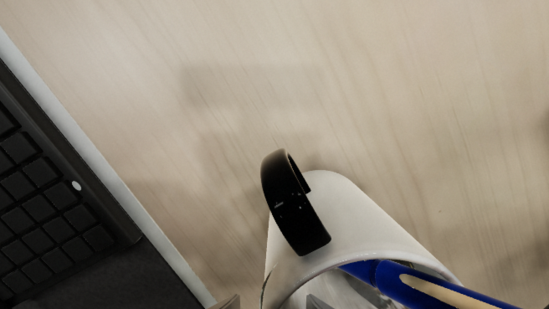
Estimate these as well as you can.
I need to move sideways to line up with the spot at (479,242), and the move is seven inches right.
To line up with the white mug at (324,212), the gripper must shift right.
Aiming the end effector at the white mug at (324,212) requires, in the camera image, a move up.
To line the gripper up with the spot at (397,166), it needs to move four inches right.
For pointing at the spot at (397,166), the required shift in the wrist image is up.
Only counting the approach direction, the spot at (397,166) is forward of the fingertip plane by three inches.
